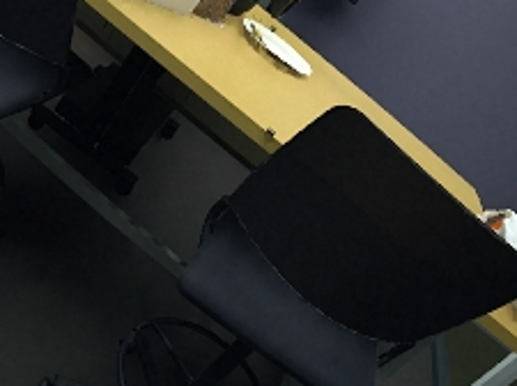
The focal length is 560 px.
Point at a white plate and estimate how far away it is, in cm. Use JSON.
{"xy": [272, 44], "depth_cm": 152.3}
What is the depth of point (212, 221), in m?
1.152
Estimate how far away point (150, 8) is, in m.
1.083
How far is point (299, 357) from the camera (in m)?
1.006
